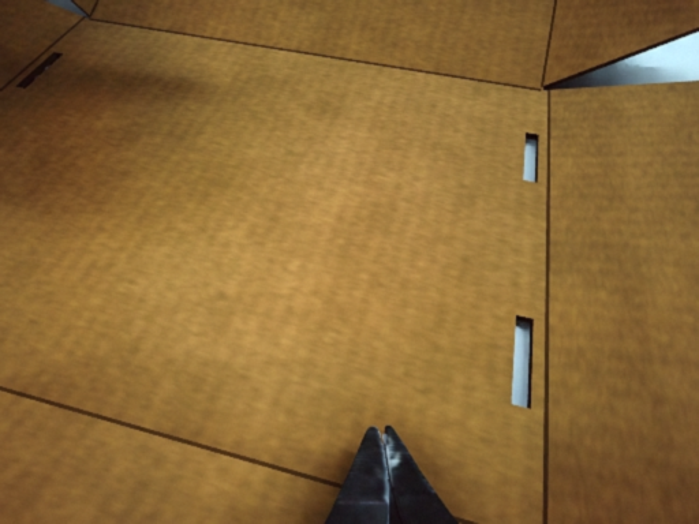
Along the camera's viewing axis, the surface at (2, 180) is 149 mm out.
Along the camera's viewing axis, the surface at (676, 191) is 137 mm out.
The surface at (347, 25) and the surface at (270, 217) are 107 mm apart.
In camera coordinates, the surface at (270, 217) has a depth of 141 mm.
